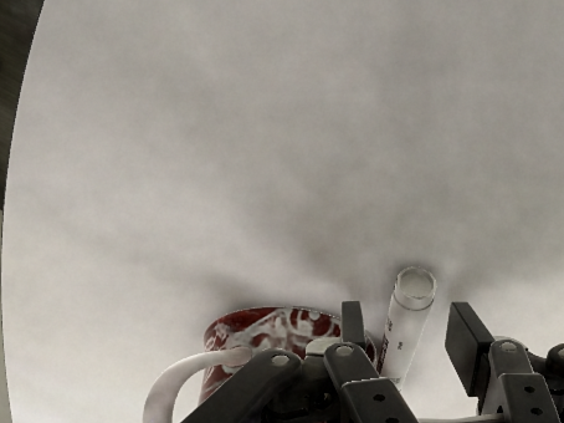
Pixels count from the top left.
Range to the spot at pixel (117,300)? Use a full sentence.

As far as I can tell, the spot at pixel (117,300) is 0.204 m from the camera.

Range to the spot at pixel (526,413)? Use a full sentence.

As far as I can tell, the spot at pixel (526,413) is 0.075 m from the camera.

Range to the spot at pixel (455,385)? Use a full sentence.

As far as I can tell, the spot at pixel (455,385) is 0.240 m from the camera.

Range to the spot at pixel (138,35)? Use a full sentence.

As far as I can tell, the spot at pixel (138,35) is 0.106 m from the camera.

